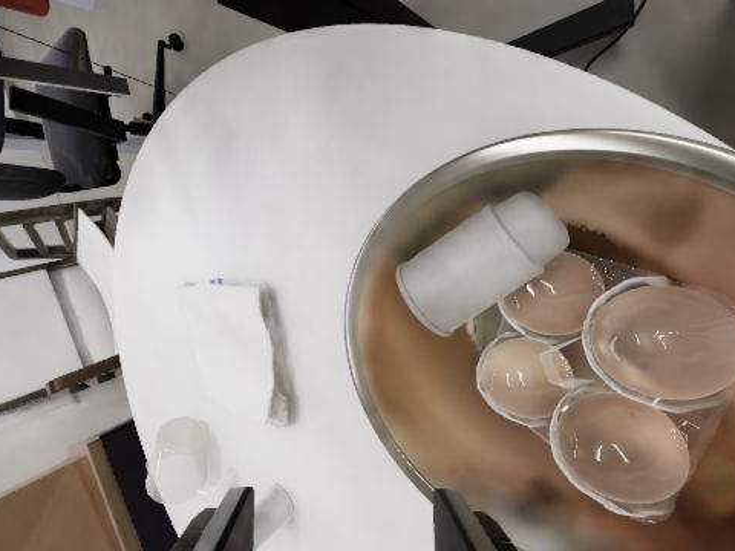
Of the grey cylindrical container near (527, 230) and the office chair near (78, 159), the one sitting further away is the office chair.
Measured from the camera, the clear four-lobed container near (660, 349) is 0.127 m away.
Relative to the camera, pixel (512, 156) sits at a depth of 0.141 m.
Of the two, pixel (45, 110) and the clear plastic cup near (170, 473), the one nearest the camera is the clear plastic cup near (170, 473).
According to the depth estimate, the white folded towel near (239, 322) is 0.348 m from the camera.
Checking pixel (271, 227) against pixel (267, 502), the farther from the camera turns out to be pixel (267, 502).
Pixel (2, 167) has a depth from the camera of 0.904 m.
